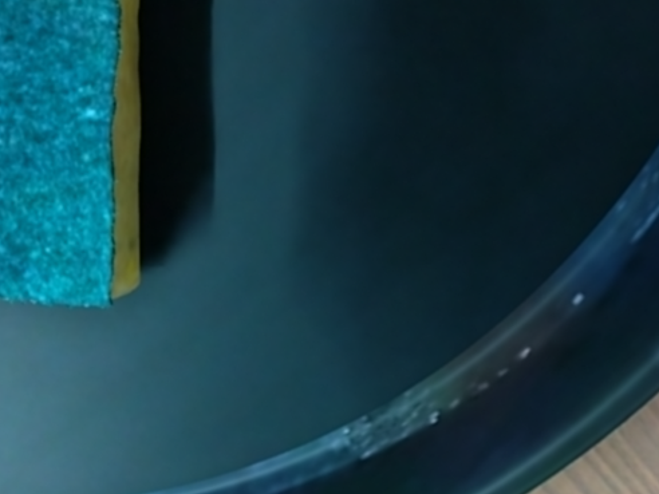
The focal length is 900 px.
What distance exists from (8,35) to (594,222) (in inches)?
4.63

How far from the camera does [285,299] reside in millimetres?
187

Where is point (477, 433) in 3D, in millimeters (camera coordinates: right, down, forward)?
(30, 38, 184)

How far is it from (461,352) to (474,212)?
0.03 meters

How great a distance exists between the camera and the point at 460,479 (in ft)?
0.59

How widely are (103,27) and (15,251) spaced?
0.04 metres

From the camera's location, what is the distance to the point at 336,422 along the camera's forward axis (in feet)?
0.64

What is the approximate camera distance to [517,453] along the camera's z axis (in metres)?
0.18

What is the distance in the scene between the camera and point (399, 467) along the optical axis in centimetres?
18.8

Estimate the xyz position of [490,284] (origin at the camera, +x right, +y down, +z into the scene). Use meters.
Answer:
(0.033, 0.008, 0.189)

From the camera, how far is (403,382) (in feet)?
0.64

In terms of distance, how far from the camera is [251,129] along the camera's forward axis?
0.18m

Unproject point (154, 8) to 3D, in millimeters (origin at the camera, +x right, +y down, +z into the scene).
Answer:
(-33, -45, 171)

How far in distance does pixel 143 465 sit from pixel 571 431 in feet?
0.30

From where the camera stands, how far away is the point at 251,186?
18.0cm

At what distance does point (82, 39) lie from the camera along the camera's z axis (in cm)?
14.5
